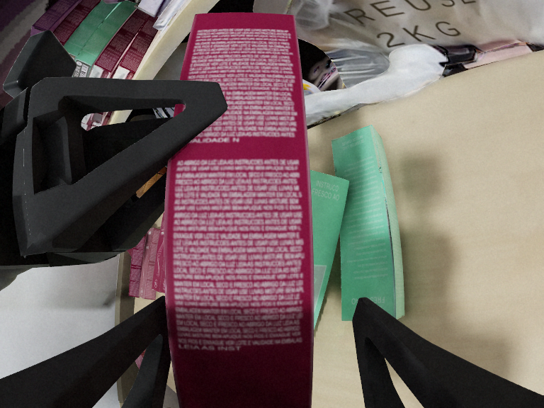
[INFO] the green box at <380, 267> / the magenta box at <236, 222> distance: 14.5 cm.
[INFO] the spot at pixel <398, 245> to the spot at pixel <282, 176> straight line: 15.6 cm.
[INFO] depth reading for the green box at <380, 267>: 17.7 cm.
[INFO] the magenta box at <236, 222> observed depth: 7.7 cm.
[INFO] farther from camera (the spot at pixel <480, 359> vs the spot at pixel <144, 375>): The spot at pixel <480, 359>.
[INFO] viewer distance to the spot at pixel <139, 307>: 58.2 cm.
